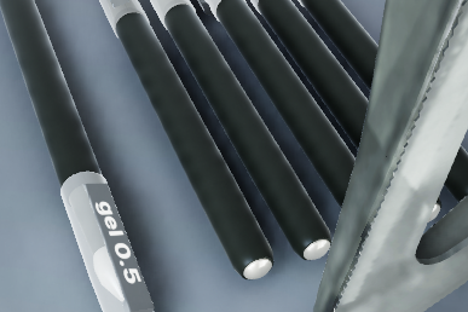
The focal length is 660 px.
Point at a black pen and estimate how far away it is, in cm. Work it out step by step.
Position in the image: (290, 29)
Edge pixels: (304, 75), (333, 55)
Span in pixels = sqrt((333 - 304)^2 + (75 - 55)^2) = 35 px
True span: about 1.0 cm
Depth = focal length * true span / span in pixels = 660 * 1.0 / 35 = 18.9 cm
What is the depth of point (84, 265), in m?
0.158
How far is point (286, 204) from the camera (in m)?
0.163
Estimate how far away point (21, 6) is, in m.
0.199
